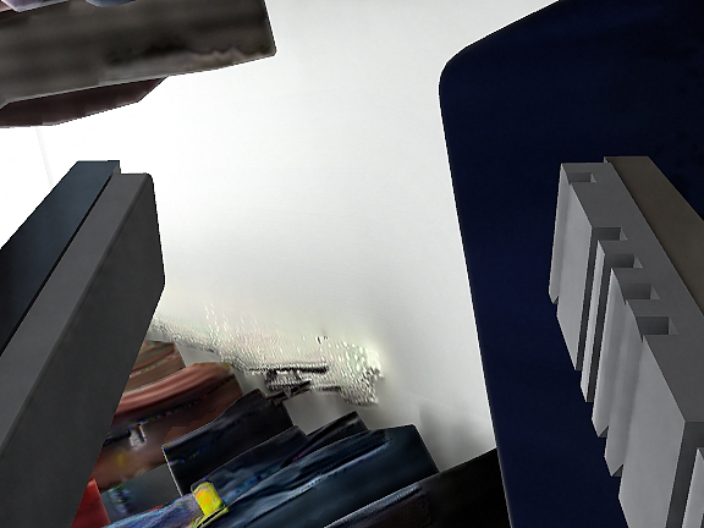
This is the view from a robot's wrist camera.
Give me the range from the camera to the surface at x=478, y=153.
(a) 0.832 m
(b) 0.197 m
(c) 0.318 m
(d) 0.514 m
(c) 0.318 m
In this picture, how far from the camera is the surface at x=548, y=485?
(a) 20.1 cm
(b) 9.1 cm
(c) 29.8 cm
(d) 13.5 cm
(c) 29.8 cm
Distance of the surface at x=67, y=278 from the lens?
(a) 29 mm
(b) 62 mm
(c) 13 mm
(b) 62 mm
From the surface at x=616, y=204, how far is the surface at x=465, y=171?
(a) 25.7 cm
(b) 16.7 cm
(a) 25.7 cm
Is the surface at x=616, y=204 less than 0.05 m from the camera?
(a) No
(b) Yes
(a) No
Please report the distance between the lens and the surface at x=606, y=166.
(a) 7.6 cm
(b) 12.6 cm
(a) 7.6 cm
